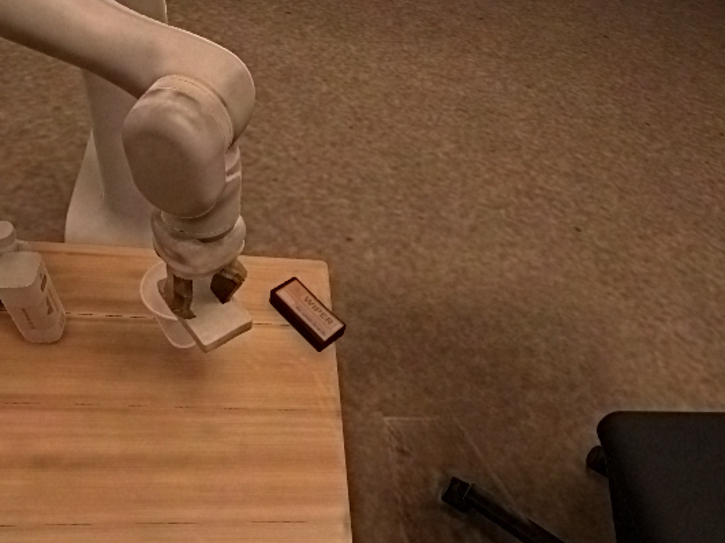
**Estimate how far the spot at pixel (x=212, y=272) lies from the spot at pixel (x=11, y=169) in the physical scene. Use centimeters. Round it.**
142 centimeters

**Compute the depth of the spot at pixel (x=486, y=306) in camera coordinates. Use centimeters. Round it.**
158 centimeters

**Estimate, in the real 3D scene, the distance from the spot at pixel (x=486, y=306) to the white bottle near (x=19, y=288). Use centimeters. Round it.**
127 centimeters

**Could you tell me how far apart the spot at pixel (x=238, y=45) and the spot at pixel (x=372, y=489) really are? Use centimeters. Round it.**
196 centimeters

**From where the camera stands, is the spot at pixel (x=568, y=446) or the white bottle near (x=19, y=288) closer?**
The white bottle near (x=19, y=288)

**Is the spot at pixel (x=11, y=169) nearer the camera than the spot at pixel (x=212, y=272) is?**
No

